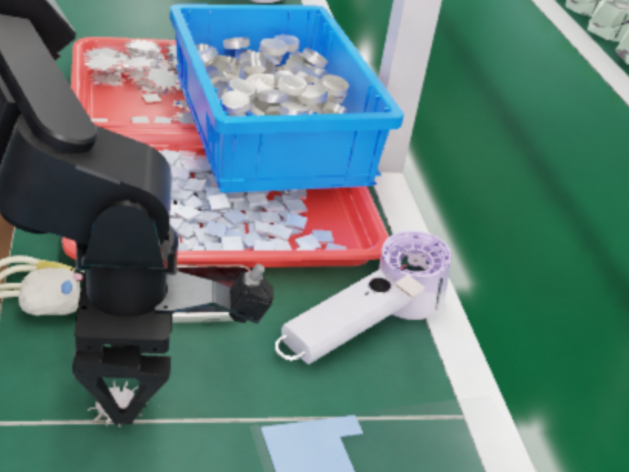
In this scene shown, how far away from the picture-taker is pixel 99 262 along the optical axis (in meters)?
0.595

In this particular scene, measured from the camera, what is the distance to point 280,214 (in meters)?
0.963

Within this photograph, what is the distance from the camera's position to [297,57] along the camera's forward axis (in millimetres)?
1108

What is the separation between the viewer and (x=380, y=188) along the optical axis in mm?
1053

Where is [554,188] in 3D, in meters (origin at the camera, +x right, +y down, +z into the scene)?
(0.285, -0.057, 1.110)

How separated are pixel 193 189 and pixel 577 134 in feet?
1.802

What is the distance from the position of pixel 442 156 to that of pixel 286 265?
326 millimetres

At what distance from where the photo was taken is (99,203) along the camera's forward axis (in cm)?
57.8

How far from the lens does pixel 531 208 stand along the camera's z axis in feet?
3.496

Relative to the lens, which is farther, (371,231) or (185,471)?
(371,231)

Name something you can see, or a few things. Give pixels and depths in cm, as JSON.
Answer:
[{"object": "white plush charm", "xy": [46, 294], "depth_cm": 78.3}, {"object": "handheld fan", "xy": [416, 288], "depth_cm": 80.1}]

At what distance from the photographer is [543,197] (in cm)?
108.9

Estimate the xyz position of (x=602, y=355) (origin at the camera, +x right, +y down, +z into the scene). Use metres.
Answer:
(0.266, 0.111, 0.868)

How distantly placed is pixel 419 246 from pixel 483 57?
61.4 centimetres

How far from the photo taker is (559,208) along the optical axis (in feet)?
3.523

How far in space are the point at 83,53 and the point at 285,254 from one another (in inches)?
19.45

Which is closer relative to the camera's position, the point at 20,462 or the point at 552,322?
the point at 20,462

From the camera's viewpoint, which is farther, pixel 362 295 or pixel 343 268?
pixel 343 268
